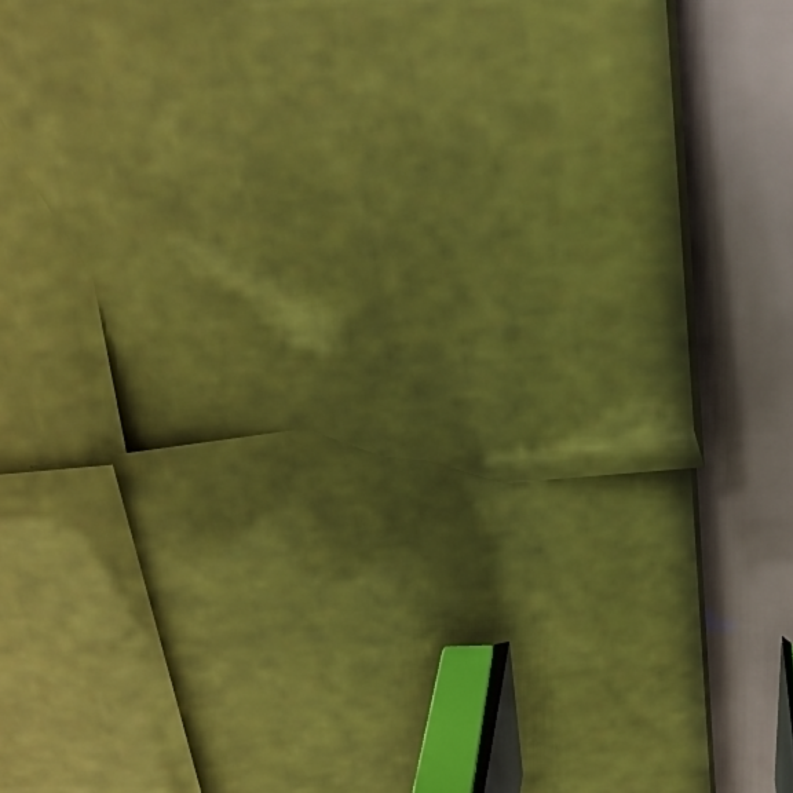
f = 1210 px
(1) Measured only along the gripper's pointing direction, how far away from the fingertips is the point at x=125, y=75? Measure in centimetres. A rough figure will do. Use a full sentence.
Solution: The axial distance from the jaws to the point at x=125, y=75 is 1 cm.
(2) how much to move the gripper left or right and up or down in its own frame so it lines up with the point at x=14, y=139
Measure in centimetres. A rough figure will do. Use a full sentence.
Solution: Aligning the claw with the point at x=14, y=139 in the gripper frame takes 8 cm left and 7 cm up.
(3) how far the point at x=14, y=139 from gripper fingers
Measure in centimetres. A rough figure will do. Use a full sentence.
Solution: The distance from the fingertips to the point at x=14, y=139 is 11 cm.
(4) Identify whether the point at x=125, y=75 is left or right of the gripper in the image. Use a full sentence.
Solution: In this image, the point at x=125, y=75 sits on the gripper's left.
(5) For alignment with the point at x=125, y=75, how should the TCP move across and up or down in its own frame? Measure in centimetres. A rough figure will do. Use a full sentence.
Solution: To center the point at x=125, y=75 on the tool axis, the gripper moves 6 cm left and 8 cm up.
